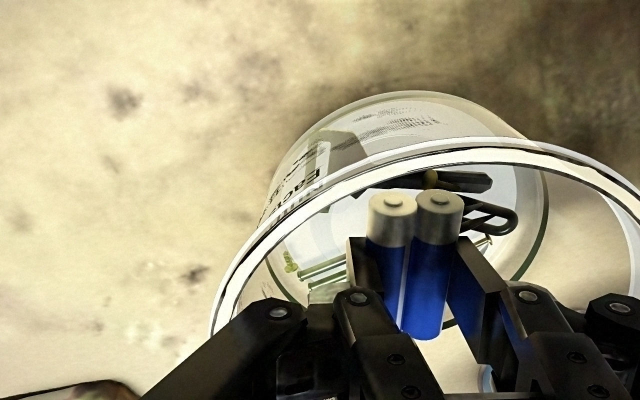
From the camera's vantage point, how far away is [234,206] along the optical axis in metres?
0.19

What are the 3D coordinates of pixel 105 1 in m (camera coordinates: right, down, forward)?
(-0.061, -0.056, 0.151)

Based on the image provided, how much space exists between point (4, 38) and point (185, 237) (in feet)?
0.27

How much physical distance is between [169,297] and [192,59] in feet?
0.31

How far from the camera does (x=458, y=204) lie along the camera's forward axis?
0.501ft

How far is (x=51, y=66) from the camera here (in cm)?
16.0

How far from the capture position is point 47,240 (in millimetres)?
191

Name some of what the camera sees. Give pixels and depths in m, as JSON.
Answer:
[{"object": "long nail", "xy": [320, 269], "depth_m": 0.195}]

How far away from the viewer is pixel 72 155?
0.17 metres

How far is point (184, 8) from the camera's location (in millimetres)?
154

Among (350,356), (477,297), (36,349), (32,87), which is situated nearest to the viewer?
(350,356)

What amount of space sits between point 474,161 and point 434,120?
30mm

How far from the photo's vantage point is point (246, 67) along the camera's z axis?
0.16 meters

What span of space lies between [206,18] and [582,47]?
11.4 centimetres

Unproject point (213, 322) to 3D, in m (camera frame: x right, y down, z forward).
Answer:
(-0.025, 0.028, 0.124)

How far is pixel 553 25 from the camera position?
0.16 metres

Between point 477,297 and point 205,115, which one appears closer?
point 477,297

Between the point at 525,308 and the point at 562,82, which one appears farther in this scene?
the point at 562,82
